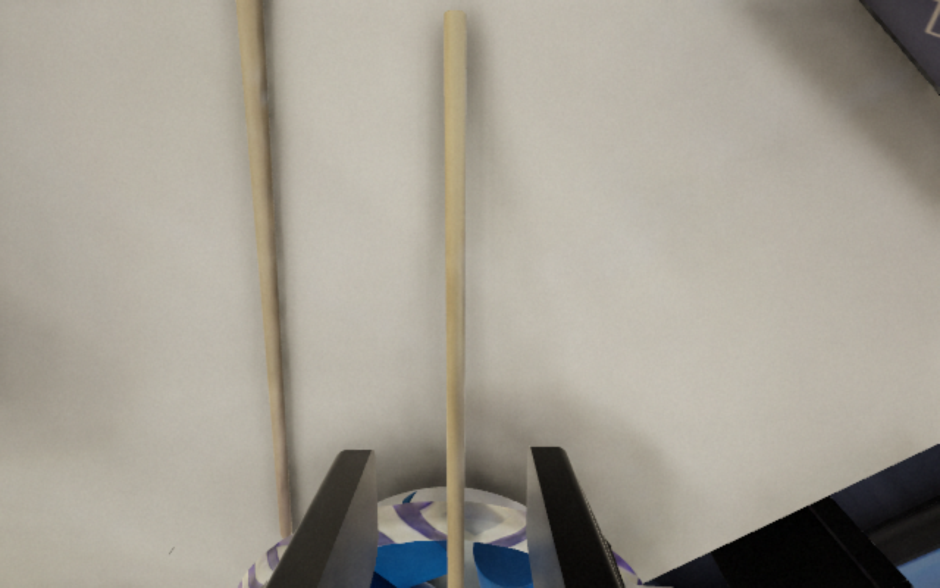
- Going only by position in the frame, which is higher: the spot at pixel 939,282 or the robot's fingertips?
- The spot at pixel 939,282
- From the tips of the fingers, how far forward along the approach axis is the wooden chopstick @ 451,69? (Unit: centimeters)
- 3.3 centimetres
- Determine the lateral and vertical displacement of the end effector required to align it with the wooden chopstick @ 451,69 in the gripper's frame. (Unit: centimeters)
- 0.1 centimetres to the left / 8.5 centimetres up
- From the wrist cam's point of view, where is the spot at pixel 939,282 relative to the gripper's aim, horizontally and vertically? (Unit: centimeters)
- 14.7 centimetres to the right / 3.2 centimetres up
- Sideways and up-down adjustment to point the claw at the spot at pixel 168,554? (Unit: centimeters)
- 12.9 centimetres to the left / 9.2 centimetres down
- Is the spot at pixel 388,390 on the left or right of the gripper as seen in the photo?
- Left
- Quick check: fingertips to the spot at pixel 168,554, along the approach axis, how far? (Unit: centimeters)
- 9.3 centimetres
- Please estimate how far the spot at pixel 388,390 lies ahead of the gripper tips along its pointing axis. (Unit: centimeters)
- 6.9 centimetres
